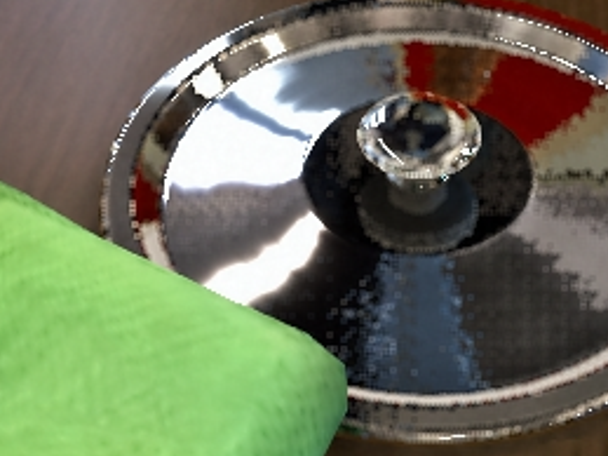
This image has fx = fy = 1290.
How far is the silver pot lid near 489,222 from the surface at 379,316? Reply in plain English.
24 mm or so.
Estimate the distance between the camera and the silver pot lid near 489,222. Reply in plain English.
Maybe 193 mm.
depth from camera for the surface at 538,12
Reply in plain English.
229 mm or so.
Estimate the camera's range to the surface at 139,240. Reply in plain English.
Depth: 192 mm.
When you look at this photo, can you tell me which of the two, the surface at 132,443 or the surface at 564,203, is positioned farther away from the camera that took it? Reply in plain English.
That would be the surface at 564,203.
